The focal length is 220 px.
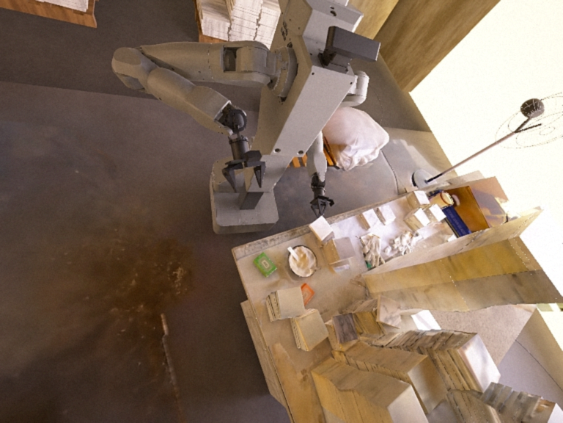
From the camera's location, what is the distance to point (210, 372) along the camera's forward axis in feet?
4.709

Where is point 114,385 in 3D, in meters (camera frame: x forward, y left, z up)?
(1.256, 0.950, -0.992)

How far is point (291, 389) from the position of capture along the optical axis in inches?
33.24

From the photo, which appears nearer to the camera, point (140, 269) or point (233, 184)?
point (233, 184)

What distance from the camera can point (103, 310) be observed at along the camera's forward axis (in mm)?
1374

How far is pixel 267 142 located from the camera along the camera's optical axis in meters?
1.013

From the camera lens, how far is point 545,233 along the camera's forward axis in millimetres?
670

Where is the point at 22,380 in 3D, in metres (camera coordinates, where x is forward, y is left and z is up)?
(1.146, 1.347, -0.878)

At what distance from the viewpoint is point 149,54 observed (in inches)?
29.26

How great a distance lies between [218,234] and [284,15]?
1482 mm

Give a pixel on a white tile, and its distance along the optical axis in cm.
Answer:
(322, 229), 113.5 cm

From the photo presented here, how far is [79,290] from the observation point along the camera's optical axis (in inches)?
54.00

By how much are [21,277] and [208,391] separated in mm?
1314

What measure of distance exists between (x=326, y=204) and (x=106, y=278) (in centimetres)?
148.9

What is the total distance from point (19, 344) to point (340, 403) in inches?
66.15

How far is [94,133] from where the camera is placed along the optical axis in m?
1.804

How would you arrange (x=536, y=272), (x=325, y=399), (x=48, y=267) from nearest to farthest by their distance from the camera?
(x=536, y=272) → (x=325, y=399) → (x=48, y=267)

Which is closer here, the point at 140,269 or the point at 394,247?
the point at 394,247
